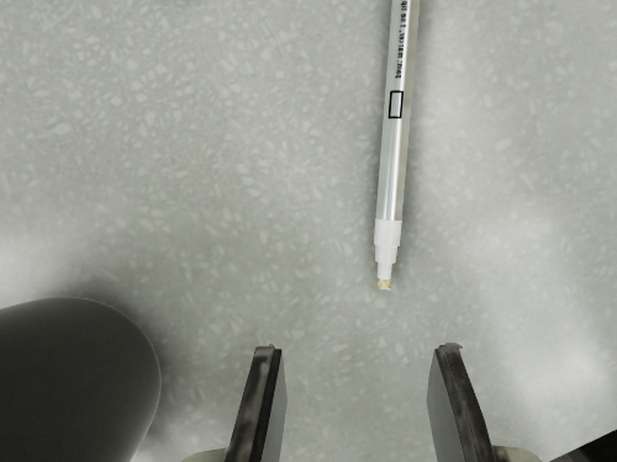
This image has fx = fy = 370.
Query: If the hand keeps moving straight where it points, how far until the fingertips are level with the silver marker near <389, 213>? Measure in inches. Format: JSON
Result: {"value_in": 2.2}
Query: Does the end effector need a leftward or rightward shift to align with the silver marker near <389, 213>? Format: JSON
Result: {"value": "right"}
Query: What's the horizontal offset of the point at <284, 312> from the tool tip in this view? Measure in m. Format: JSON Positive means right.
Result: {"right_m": -0.029}
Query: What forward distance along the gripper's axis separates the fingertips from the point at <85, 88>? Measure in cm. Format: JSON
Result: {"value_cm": 8.3}
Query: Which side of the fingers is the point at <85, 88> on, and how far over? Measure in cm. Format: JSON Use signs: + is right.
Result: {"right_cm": -10.9}
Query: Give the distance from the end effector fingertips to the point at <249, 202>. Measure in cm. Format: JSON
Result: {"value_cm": 8.2}
